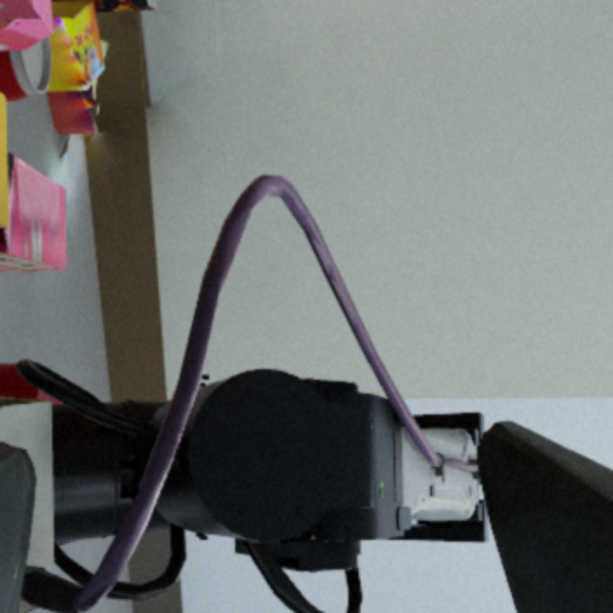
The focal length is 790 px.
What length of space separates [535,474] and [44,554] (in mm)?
166

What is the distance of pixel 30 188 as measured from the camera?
14.72 inches

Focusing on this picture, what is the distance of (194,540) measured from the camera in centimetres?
138.8

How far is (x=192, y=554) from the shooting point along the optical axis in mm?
1397

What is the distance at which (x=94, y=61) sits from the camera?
91.8 cm

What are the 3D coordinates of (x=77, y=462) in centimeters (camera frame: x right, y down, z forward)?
(-8.8, 6.0, 29.3)

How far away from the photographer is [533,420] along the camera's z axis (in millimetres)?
1329

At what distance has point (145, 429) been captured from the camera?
0.281 m

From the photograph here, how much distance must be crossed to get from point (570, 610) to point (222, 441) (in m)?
0.150

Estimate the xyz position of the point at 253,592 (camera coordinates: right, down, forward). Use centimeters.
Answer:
(-9.8, 53.4, 142.4)

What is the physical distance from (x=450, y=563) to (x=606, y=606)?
1.394 m

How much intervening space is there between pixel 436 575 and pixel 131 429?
1.261m

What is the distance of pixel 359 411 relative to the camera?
0.901 ft

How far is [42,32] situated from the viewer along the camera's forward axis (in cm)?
33.3

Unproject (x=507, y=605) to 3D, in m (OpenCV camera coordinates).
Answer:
(0.367, 0.549, 1.438)

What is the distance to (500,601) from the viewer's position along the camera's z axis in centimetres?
143.6
